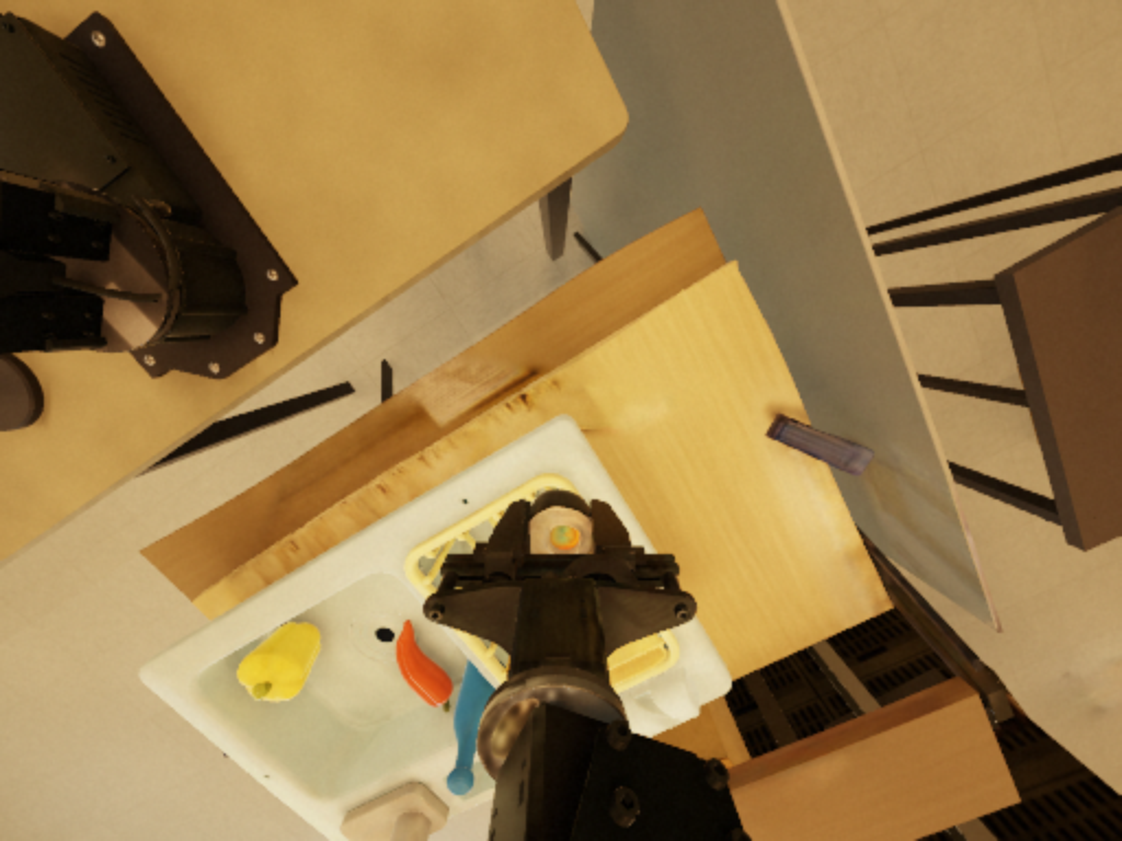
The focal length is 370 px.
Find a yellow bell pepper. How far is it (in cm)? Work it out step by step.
Location: (259, 671)
Edges: (262, 641), (304, 683)
Apparent span = sqrt((304 - 262)**2 + (683 - 641)**2) = 59 px
True span ~ 4.9 cm
Distance from the camera = focal length * true span / apparent span = 370 * 4.9 / 59 = 30.7 cm
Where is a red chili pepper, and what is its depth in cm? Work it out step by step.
Location: (437, 690)
Edges: (398, 638), (449, 709)
Apparent span = sqrt((449 - 398)**2 + (709 - 638)**2) = 87 px
True span ~ 8.0 cm
Distance from the camera = focal length * true span / apparent span = 370 * 8.0 / 87 = 34.0 cm
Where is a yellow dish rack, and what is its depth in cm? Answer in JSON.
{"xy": [529, 491], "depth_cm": 23.8}
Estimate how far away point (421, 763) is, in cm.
31.2
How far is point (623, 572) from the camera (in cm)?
14.3
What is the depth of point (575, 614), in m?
0.12
